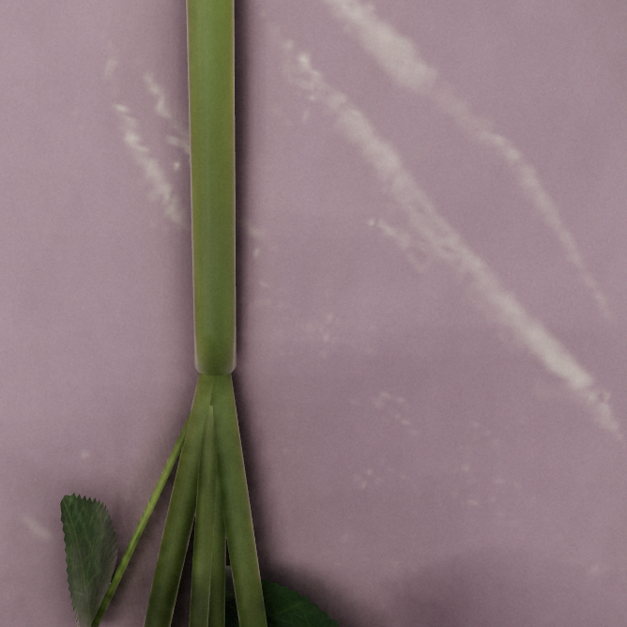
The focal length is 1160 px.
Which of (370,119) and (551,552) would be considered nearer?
(370,119)

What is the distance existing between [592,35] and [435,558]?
0.074 meters

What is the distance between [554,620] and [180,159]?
0.086m

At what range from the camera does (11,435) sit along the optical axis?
15.7cm

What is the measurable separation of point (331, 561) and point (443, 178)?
5.7 centimetres

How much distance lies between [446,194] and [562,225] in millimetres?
15

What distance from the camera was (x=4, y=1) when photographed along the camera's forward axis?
0.137m

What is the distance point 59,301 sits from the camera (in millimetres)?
151

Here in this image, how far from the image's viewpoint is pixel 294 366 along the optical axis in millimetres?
155

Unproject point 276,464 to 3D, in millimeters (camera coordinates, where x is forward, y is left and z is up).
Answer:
(160, 5, -21)

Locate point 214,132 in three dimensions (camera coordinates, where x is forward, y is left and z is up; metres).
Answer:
(0.135, 0.012, 0.021)

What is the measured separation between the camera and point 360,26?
0.458 ft

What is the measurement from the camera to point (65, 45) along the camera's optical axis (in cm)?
13.9

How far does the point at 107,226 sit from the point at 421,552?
0.064m

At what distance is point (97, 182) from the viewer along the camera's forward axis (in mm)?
145

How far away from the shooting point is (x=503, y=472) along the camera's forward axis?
6.34 inches

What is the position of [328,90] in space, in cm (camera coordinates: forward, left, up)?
(14.2, -0.2, 2.7)

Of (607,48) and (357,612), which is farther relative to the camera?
(357,612)

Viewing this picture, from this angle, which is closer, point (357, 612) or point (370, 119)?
point (370, 119)

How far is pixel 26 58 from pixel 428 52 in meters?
0.048

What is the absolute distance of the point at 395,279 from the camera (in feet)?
0.495
